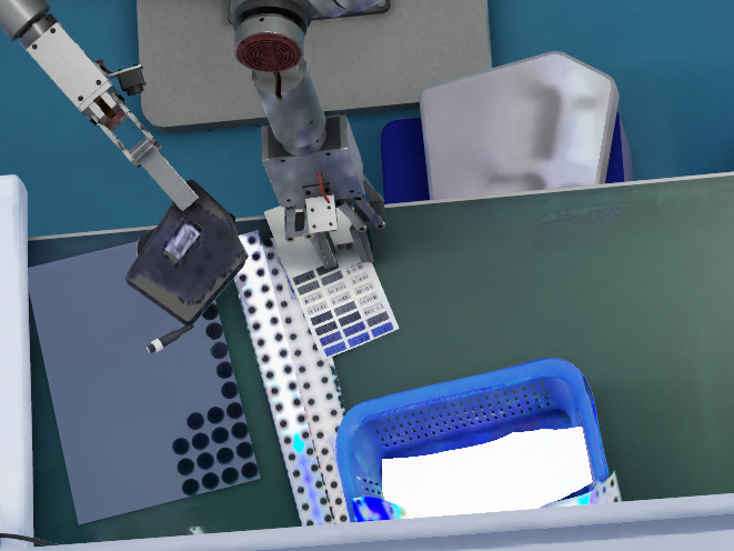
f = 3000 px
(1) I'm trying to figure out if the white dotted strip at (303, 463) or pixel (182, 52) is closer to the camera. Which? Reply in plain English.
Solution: The white dotted strip at (303, 463), it seems.
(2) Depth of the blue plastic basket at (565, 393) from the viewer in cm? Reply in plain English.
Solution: Around 287 cm.
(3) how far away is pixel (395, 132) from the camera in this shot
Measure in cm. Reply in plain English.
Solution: That's 337 cm.
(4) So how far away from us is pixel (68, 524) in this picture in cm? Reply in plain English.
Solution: Its depth is about 298 cm.
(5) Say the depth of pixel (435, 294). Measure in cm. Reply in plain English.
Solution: It's roughly 296 cm from the lens.
